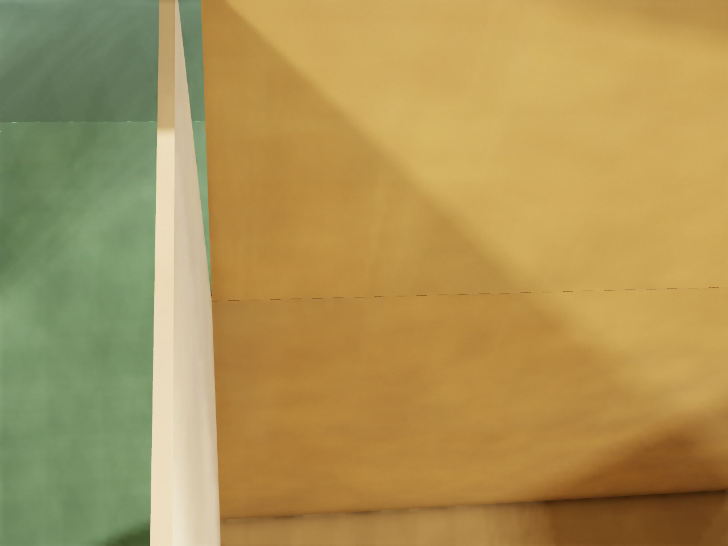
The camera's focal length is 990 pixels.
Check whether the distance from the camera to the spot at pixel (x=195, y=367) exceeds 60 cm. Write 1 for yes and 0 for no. 0
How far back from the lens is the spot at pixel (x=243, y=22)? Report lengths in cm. 42.5 cm
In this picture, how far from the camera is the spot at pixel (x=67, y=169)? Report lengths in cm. 114.6 cm
